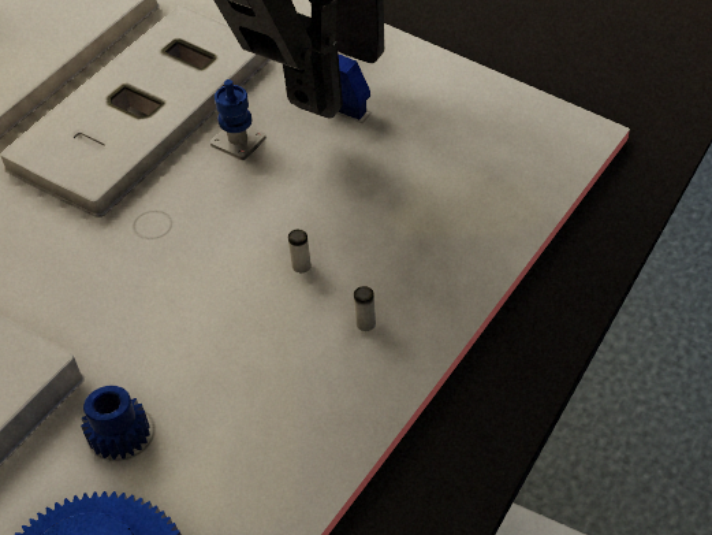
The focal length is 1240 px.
Where along the depth axis is the surface at column 110, row 383, counting from the camera (cm)? approx. 47.4 centimetres
How far away does the surface at column 630, row 448 sit from the point where this was shot (cm)? approx. 142.5 centimetres
Would the surface at column 305, row 218 be more than 35 centimetres from the camera in this shot? Answer yes or no. yes
camera to the surface at column 617, row 201 distance pls
Report lengths in cm. approx. 53.2 centimetres
Which is the more distant of the surface at column 472, row 237 and the surface at column 201, row 480? the surface at column 472, row 237
